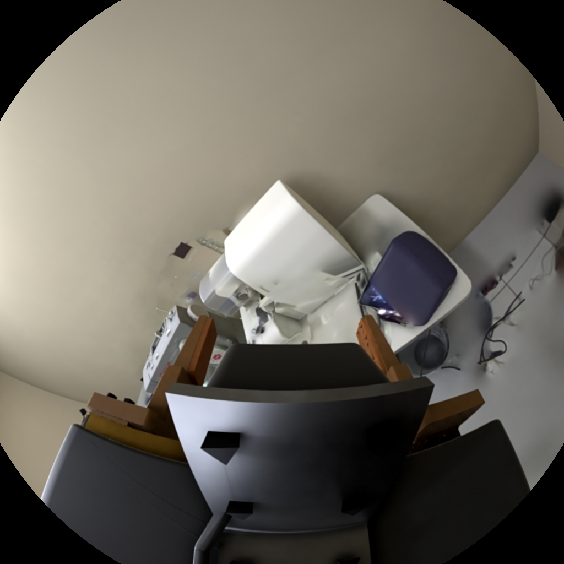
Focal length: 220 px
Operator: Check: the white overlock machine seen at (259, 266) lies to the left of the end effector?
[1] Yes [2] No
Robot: 1
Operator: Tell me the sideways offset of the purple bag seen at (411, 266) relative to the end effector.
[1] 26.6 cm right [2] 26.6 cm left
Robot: 1
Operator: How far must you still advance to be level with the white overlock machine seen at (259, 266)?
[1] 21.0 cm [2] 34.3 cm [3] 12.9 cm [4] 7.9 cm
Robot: 2
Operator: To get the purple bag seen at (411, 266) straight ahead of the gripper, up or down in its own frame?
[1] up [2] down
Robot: 2
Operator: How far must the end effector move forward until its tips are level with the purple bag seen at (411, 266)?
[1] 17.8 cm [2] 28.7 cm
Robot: 2
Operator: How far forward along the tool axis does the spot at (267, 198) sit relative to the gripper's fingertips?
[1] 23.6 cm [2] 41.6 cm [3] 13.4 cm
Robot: 2
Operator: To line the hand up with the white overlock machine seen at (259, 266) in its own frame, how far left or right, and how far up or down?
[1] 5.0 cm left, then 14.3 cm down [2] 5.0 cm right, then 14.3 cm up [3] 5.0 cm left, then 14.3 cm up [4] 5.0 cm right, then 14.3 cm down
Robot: 1
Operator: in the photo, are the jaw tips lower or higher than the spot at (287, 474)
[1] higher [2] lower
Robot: 1
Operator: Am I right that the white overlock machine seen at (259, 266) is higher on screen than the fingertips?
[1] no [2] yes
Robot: 2
